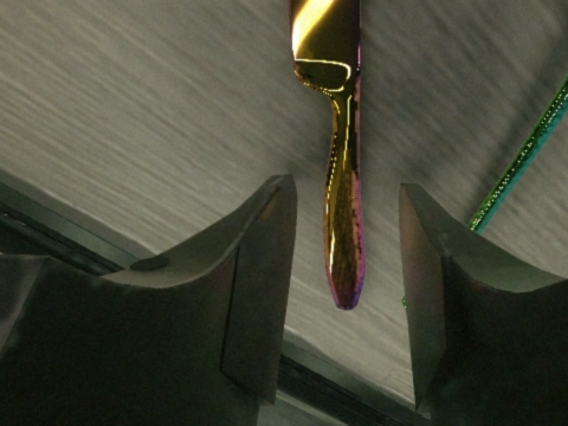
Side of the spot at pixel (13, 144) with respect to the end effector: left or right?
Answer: Left.
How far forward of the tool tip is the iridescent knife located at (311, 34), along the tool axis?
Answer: 22 mm.
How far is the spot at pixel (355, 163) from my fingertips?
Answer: 8 mm.
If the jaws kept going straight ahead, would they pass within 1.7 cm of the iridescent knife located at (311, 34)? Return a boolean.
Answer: False
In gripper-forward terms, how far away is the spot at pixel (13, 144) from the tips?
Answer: 14 mm.
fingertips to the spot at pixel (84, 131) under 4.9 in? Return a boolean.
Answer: True
